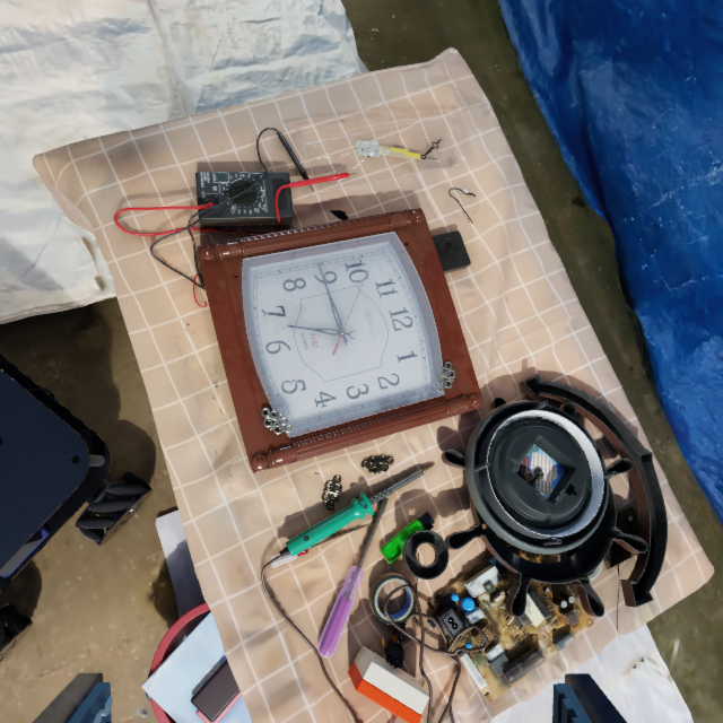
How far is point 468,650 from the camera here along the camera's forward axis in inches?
24.57

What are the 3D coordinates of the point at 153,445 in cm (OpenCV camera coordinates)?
(-46.9, 18.9, 113.8)

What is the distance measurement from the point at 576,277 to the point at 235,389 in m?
1.170

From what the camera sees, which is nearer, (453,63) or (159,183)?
(159,183)

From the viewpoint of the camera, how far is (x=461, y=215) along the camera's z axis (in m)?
0.780

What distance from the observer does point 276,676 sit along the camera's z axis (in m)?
0.595

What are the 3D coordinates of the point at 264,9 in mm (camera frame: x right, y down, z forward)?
(-271, -988, 1421)

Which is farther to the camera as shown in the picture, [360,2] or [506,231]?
[360,2]

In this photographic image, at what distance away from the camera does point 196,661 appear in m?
0.918

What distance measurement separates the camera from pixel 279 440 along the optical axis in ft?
2.043

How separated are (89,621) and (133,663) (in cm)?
12.5

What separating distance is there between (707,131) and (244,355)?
1.366m

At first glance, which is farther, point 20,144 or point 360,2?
point 360,2

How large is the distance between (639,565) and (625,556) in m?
0.033

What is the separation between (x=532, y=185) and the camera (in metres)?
1.490

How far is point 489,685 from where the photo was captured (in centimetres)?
63.3

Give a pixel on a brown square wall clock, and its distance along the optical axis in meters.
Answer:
(305, 315), 0.657 meters

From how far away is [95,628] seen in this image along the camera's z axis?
1045 mm
